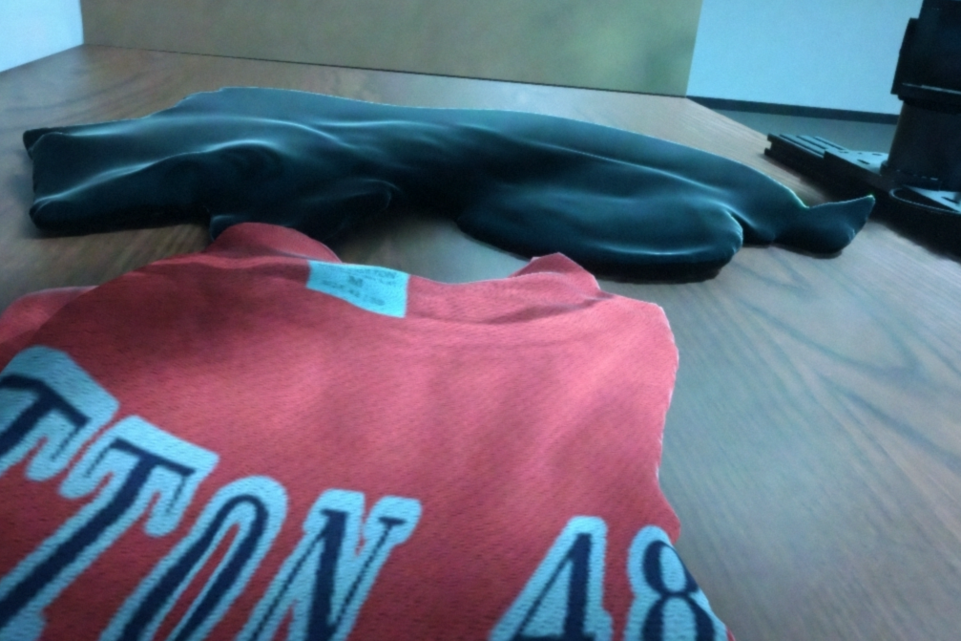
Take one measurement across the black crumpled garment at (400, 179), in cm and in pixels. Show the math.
Real size ≈ 52.0 cm
Endpoints: (26, 149), (868, 217)
Size in pixels = sqrt((868 - 26)^2 + (217 - 149)^2) = 845 px
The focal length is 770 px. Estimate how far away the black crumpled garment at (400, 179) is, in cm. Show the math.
Depth = focal length * real size / size in pixels = 770 * 52.0 / 845 = 47.4 cm
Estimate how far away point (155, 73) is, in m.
0.828
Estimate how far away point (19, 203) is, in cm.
42.0
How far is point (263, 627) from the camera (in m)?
0.131
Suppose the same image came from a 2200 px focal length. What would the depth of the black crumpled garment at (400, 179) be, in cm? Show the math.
Depth = focal length * real size / size in pixels = 2200 * 52.0 / 845 = 135.4 cm
